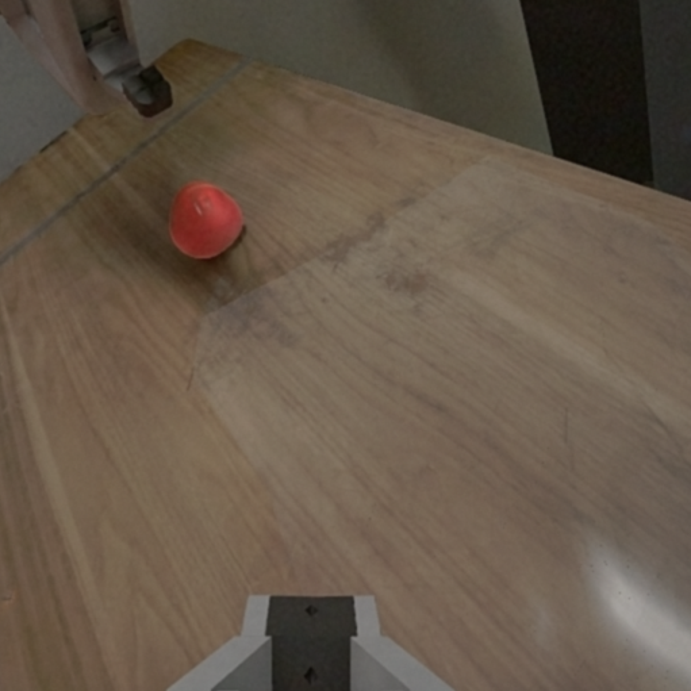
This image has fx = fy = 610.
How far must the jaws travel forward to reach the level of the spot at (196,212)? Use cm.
34.0 cm.
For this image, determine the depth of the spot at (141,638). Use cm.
31.8 cm.
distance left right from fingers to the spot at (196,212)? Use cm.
9.0 cm left.
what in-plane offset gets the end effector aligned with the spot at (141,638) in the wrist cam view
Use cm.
8.9 cm left, 11.6 cm down.
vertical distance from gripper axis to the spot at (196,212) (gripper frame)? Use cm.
11.0 cm up.
